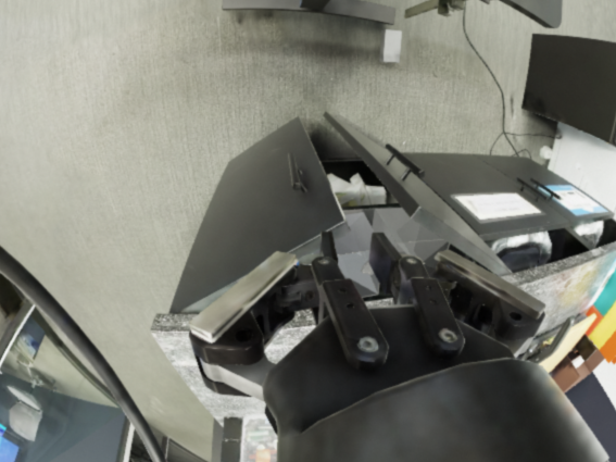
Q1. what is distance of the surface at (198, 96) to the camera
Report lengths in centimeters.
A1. The estimated depth of the surface at (198, 96) from the camera is 93.0 cm.

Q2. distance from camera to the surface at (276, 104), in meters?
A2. The camera is separated from the surface at (276, 104) by 0.989 m.

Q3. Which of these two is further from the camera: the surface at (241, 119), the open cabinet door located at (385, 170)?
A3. Of the surface at (241, 119) and the open cabinet door located at (385, 170), the one sitting further away is the surface at (241, 119).

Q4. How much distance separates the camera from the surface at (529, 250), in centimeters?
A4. From the viewpoint of this photo, the surface at (529, 250) is 68.4 cm away.

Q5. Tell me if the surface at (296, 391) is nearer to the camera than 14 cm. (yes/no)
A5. Yes.

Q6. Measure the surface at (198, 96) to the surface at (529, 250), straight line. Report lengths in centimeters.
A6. As the crow flies, the surface at (198, 96) to the surface at (529, 250) is 127.7 cm.

